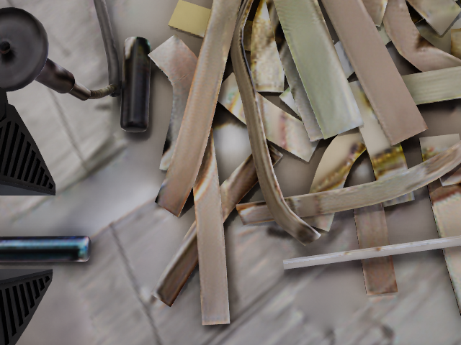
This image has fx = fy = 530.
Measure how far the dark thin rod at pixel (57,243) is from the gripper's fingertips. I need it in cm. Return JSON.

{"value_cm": 3.5}

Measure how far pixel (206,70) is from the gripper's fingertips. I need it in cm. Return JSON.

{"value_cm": 10.6}

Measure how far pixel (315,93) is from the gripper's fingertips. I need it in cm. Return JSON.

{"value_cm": 13.4}

